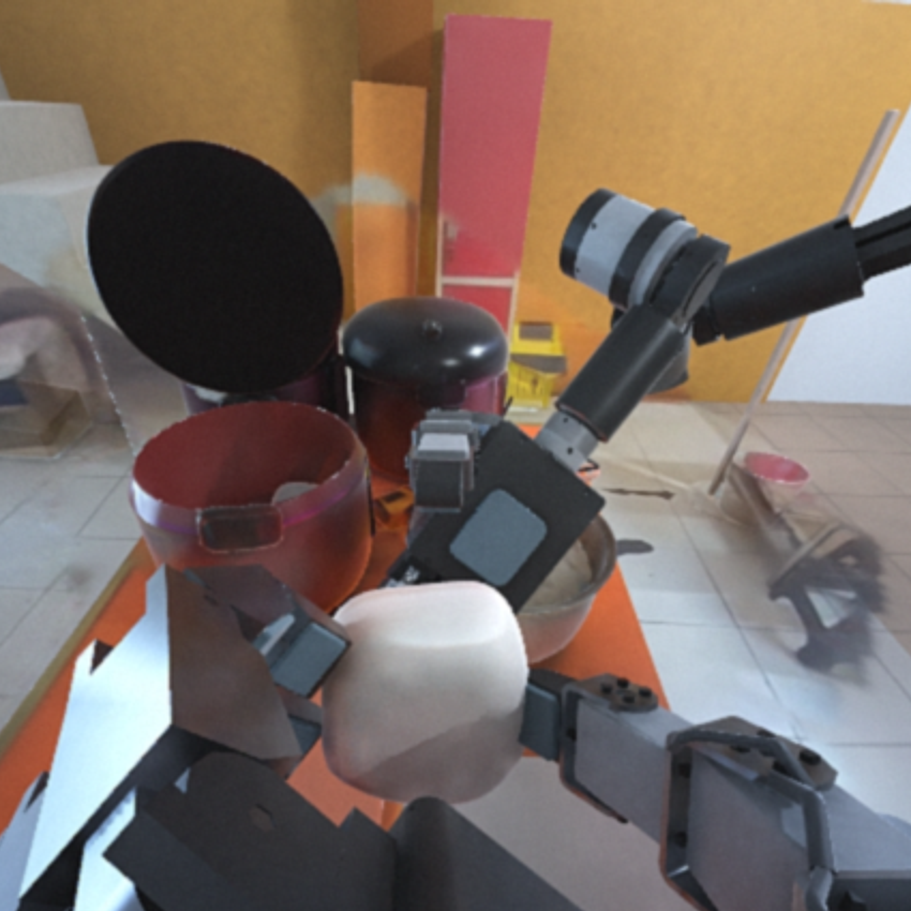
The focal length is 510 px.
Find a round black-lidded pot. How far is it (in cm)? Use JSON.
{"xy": [251, 271], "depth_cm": 58.7}
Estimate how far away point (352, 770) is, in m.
0.177
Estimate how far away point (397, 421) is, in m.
0.801
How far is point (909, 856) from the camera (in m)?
0.092
